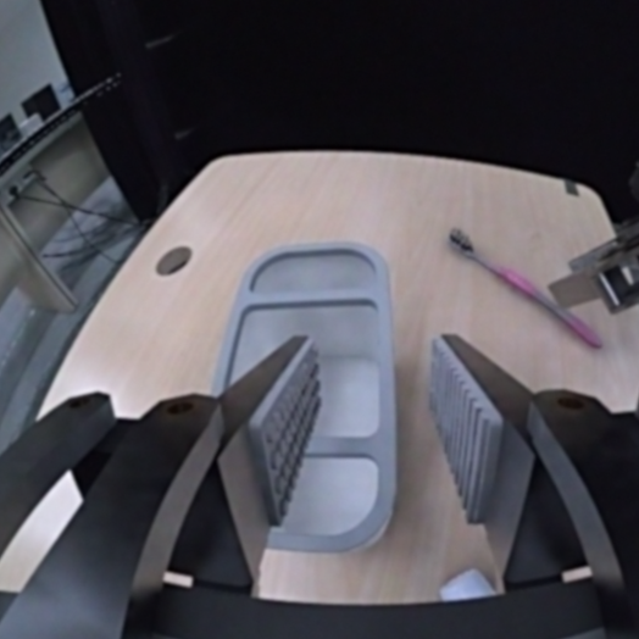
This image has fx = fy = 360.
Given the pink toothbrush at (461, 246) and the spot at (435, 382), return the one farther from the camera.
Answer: pink toothbrush at (461, 246)
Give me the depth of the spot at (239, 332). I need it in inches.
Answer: 6.8
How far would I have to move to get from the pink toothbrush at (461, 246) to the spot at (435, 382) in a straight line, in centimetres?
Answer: 27.4
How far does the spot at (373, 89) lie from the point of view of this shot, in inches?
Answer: 47.7
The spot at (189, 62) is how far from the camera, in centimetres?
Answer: 118.9
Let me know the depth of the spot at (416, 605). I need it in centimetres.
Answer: 1.9
